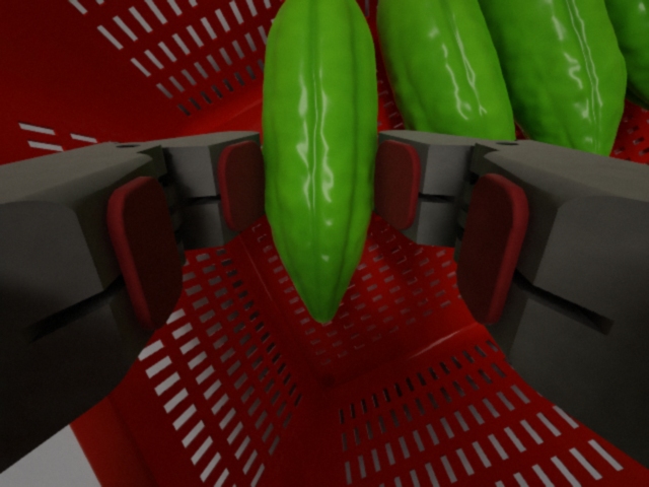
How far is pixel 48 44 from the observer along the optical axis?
0.388 ft

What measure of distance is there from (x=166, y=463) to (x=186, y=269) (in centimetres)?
7.7

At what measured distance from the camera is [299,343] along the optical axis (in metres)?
0.20

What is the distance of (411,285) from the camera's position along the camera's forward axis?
19.1 cm

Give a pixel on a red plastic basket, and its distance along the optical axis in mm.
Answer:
(138,418), 100 mm

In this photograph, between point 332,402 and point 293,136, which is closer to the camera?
point 293,136

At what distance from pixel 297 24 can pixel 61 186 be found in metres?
0.10

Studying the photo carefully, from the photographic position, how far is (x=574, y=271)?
0.05 meters

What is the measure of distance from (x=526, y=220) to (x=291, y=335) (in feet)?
0.54

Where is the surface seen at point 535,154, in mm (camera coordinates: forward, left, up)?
(70, -48, 20)

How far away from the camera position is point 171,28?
13.5 cm

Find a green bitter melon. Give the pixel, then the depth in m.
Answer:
[319, 37], 0.112 m

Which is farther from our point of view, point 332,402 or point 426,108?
point 332,402

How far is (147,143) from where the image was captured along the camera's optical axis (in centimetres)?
8.9

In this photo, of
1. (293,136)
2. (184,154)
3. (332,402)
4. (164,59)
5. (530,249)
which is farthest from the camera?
(332,402)

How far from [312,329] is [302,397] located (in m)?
0.04

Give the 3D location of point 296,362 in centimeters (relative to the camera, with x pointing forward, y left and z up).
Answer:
(19.5, 1.7, -7.5)

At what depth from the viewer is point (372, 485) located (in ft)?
0.45

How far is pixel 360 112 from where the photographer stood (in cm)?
12.0
